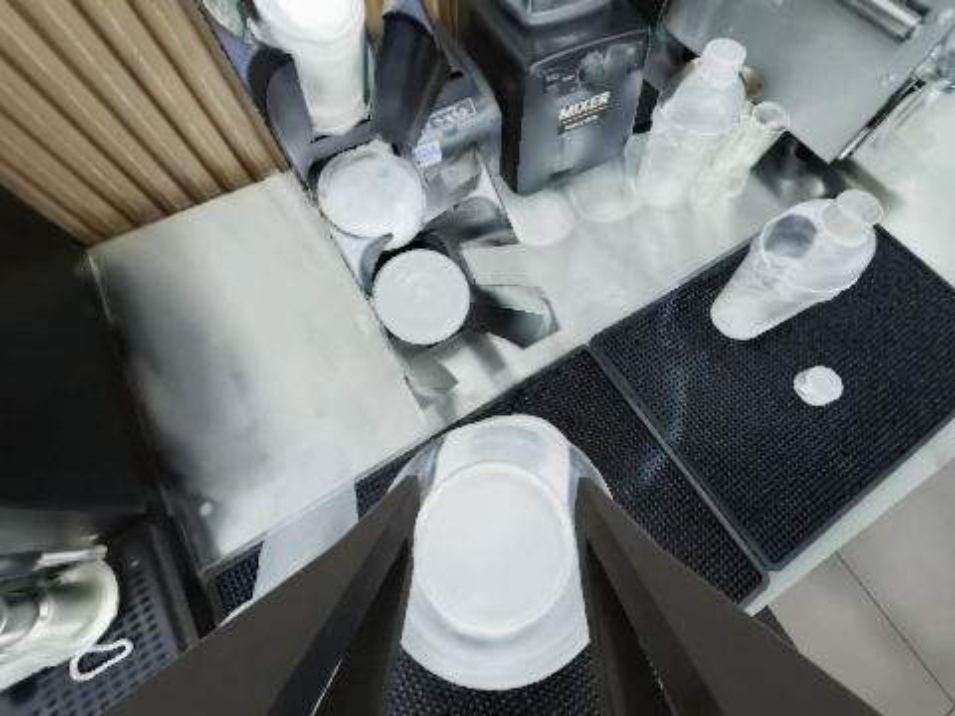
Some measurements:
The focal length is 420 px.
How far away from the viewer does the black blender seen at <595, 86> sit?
approximately 483 millimeters
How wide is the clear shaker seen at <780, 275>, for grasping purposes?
approximately 86 millimeters
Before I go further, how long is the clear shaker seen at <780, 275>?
approximately 180 millimeters
